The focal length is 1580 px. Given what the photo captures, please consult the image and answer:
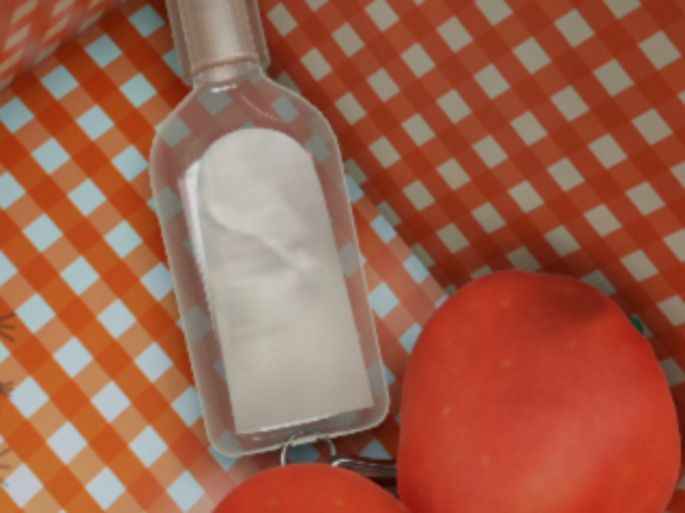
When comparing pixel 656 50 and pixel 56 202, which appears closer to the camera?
pixel 656 50

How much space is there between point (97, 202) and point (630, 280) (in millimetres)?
98

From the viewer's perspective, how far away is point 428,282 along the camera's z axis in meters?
0.312

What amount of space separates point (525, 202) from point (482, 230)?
13 mm

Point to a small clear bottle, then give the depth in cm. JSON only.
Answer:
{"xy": [267, 220], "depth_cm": 27.9}

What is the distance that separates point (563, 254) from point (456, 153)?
0.027 metres

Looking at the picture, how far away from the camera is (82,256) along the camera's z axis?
0.284 meters

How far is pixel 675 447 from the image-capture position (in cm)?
27.6

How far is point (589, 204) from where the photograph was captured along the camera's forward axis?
0.925ft

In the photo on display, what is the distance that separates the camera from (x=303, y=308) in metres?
0.279

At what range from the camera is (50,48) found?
11.14 inches

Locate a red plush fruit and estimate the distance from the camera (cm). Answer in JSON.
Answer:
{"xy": [548, 443], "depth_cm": 25.2}

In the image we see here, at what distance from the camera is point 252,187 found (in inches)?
11.01

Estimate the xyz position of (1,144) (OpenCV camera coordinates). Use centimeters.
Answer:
(-6.1, -2.0, 28.3)

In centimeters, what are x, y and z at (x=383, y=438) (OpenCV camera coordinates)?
(0.8, 3.5, 30.2)

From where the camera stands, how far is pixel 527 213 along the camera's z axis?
0.953ft

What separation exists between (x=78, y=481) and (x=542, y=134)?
0.101 m
